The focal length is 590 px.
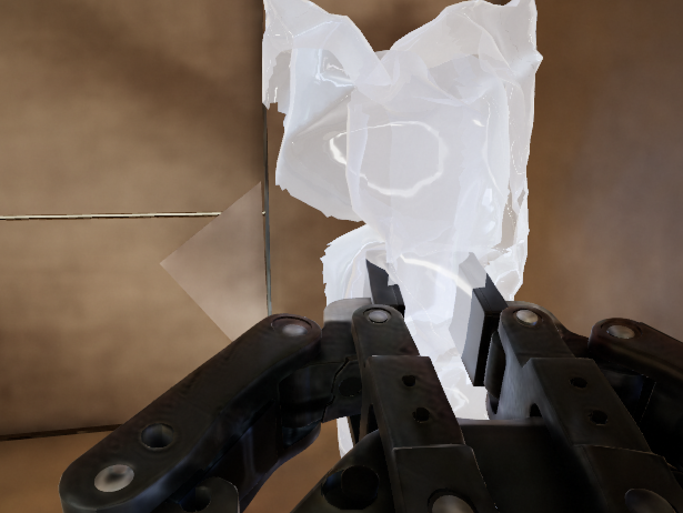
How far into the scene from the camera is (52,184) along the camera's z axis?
0.769 ft

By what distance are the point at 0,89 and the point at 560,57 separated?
0.672ft

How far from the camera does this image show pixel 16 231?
23.7cm

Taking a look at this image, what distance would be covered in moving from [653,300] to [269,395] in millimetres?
119

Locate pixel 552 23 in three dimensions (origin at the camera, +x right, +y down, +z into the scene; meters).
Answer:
(0.075, -0.083, 0.210)

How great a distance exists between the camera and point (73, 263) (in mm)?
246

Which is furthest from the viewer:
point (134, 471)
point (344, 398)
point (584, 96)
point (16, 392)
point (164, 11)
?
point (16, 392)

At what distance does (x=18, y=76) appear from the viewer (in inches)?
8.62

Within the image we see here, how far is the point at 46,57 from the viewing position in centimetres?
21.9

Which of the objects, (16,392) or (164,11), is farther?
(16,392)

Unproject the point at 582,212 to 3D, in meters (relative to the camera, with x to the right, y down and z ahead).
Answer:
(0.081, -0.015, 0.199)

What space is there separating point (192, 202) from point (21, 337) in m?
0.093

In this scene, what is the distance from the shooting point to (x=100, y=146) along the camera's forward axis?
0.766 ft

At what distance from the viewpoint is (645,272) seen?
0.171 metres

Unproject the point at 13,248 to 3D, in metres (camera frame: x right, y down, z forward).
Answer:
(-0.134, -0.003, 0.239)

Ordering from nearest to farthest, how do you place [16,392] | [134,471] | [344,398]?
[134,471] → [344,398] → [16,392]

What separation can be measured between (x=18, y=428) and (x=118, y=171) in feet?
0.414

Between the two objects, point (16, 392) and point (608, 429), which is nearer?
point (608, 429)

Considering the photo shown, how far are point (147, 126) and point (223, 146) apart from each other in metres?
0.031

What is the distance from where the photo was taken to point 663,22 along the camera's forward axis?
6.25 inches

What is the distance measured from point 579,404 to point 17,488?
8.93 inches

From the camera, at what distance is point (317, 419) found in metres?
0.123

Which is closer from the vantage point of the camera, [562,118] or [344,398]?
[344,398]
